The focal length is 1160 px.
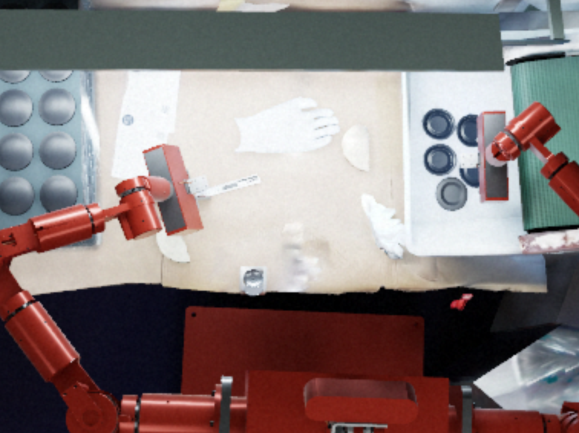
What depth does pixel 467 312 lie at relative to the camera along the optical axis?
3013 millimetres

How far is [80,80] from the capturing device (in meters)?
2.045

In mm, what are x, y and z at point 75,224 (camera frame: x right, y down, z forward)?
(-345, 12, 1887)

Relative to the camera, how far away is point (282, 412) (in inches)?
68.06

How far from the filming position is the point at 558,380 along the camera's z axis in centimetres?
240.9

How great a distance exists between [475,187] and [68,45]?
89.8cm

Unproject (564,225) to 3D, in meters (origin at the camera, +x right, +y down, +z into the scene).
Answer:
(0.499, 0.017, 2.094)

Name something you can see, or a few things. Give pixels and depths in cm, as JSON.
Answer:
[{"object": "white cotton glove", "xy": [282, 132], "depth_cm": 228.6}, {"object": "dark round disc", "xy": [443, 124], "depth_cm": 230.9}, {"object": "shallow round container", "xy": [449, 187], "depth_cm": 229.2}, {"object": "white cloth", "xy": [389, 242], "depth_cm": 224.2}]

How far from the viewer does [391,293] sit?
3.008 meters

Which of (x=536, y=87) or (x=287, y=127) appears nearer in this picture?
(x=536, y=87)

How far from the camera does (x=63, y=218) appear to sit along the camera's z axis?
74.14 inches

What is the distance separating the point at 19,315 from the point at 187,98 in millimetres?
633

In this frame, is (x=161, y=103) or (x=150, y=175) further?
(x=161, y=103)

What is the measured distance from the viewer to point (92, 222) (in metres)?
1.913

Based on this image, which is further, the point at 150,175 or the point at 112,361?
the point at 112,361

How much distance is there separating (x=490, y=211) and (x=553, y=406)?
0.444 m

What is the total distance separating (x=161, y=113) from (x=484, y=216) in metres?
0.669

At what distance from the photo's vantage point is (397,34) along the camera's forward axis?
181.1 centimetres
